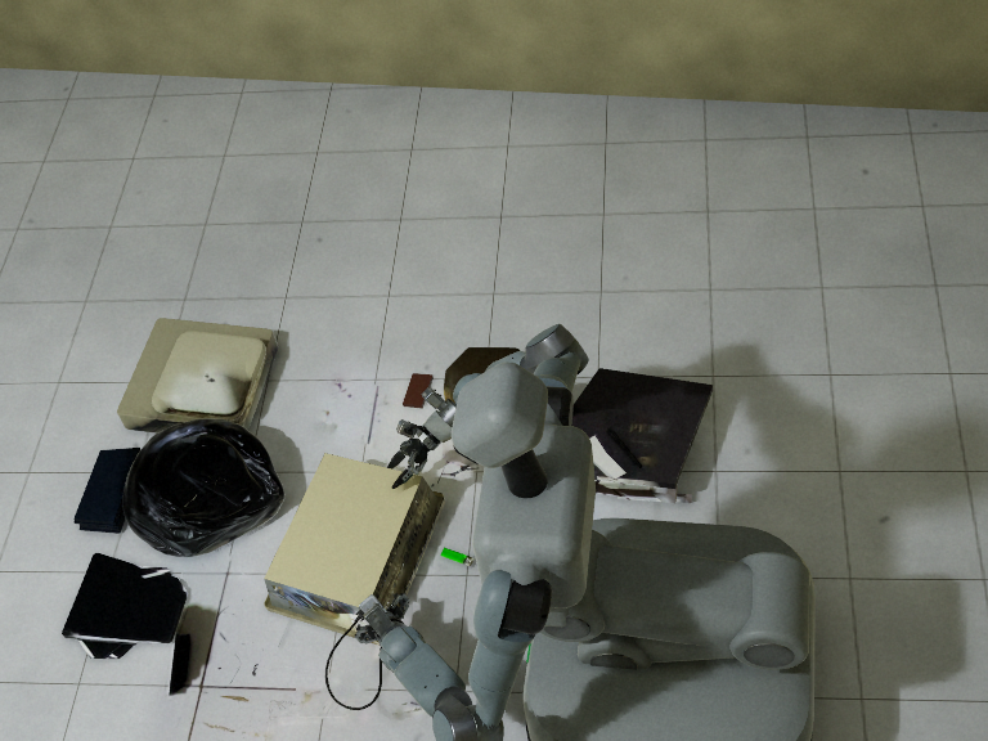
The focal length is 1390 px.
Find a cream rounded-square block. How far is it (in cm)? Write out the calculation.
Position in the image: (209, 385)
Opposite edges: (163, 370), (255, 381)
Size in pixels = sqrt((255 - 163)^2 + (381 - 370)^2) = 93 px
Real size ≈ 25.8 cm
Distance from the camera = focal length * real size / size in pixels = 1390 * 25.8 / 93 = 385.6 cm
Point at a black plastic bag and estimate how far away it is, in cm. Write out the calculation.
Position in the image: (152, 503)
Opposite edges: (127, 522), (266, 450)
Size in pixels = sqrt((266 - 127)^2 + (522 - 450)^2) = 157 px
Real size ≈ 39.3 cm
Distance from the camera = focal length * real size / size in pixels = 1390 * 39.3 / 157 = 347.9 cm
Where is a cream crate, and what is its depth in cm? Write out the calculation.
Position in the image: (322, 560)
Opposite edges: (319, 626), (385, 467)
Size in pixels = sqrt((385 - 319)^2 + (626 - 467)^2) = 172 px
Real size ≈ 41.1 cm
Distance from the camera = focal length * real size / size in pixels = 1390 * 41.1 / 172 = 332.1 cm
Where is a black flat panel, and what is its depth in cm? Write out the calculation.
Position in the image: (135, 602)
Opposite edges: (116, 640), (139, 566)
Size in pixels = sqrt((139 - 116)^2 + (640 - 566)^2) = 77 px
Real size ≈ 20.0 cm
Distance from the camera = focal length * real size / size in pixels = 1390 * 20.0 / 77 = 361.0 cm
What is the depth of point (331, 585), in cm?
322.8
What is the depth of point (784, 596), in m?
2.734
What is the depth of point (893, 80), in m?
4.128
